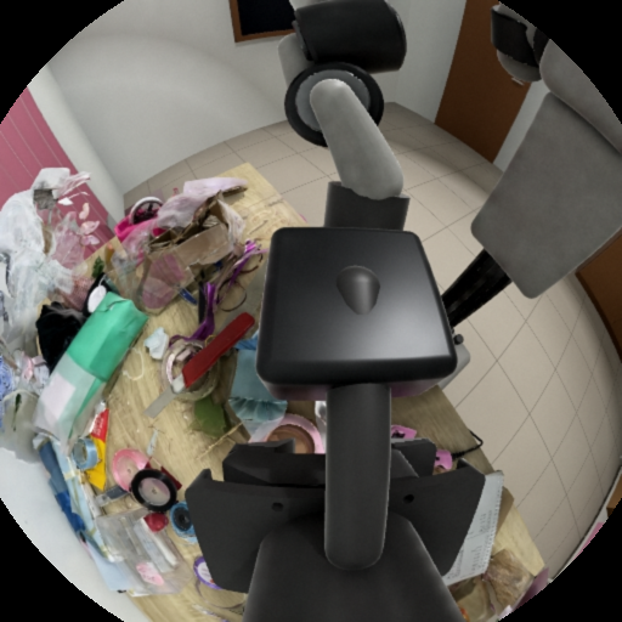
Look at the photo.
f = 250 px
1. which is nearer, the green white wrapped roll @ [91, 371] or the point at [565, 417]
the green white wrapped roll @ [91, 371]
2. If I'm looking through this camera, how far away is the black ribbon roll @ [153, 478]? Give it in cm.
around 24.9cm
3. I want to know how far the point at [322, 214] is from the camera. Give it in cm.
around 143.4cm
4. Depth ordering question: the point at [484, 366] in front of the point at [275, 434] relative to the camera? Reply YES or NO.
NO
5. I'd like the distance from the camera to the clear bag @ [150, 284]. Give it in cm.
around 34.4cm
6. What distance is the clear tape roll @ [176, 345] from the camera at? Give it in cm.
around 34.3cm
